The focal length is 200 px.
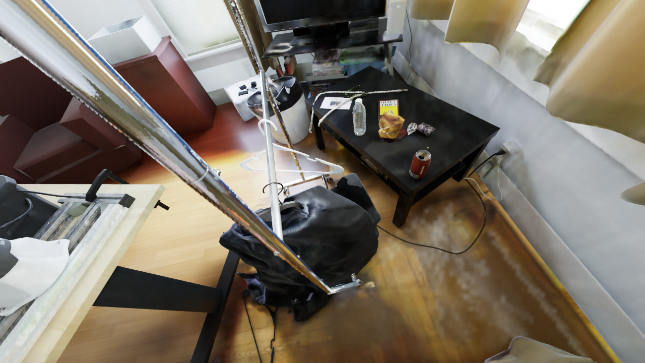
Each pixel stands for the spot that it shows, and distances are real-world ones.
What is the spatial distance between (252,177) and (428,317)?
1427mm

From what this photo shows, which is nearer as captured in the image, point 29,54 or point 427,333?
point 29,54

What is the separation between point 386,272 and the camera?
1.081m

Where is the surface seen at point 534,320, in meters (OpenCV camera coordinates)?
(0.913, 0.598, 0.876)

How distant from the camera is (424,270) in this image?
1055mm

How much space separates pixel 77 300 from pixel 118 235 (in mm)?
174

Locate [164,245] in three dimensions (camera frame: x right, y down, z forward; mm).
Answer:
(-1107, 450, 1425)

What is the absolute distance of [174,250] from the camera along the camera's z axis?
1.390 metres

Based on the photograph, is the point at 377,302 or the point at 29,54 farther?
the point at 377,302

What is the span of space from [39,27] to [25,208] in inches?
37.56

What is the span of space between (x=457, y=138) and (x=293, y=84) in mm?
1136

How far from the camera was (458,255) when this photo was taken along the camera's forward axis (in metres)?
1.064

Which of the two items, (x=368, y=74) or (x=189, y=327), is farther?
(x=368, y=74)

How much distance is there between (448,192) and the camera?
4.152 ft

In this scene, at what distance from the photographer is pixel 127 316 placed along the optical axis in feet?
3.933

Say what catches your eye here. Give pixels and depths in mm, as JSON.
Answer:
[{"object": "clothes hanging rack", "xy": [20, 28], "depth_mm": 87}, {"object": "clear water bottle", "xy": [360, 110], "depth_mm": 947}, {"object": "crumpled golden-brown wrapper", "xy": [387, 125], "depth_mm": 976}, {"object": "white hangers", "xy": [275, 146], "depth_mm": 664}, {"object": "red soda can", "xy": [421, 163], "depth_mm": 792}]

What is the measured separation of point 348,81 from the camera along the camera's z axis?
53.87 inches

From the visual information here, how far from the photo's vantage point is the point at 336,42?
1533mm
